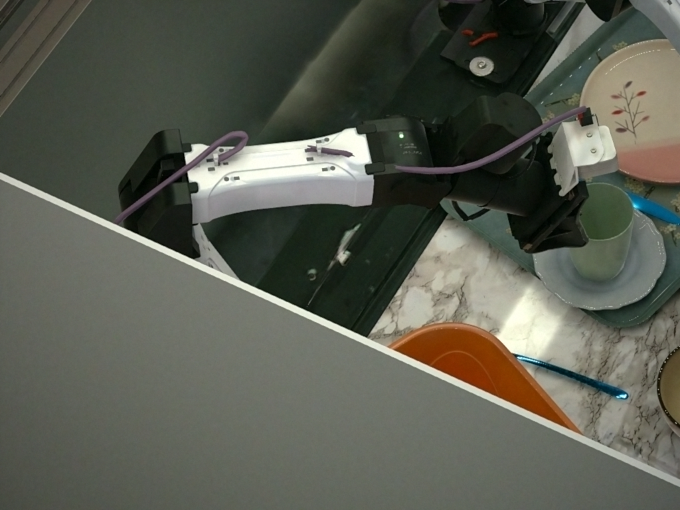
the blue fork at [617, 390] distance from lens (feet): 9.0
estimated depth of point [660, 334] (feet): 9.1
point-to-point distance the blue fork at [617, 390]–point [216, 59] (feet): 2.2
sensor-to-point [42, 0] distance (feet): 10.2
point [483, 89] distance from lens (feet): 9.8
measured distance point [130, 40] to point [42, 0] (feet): 0.4
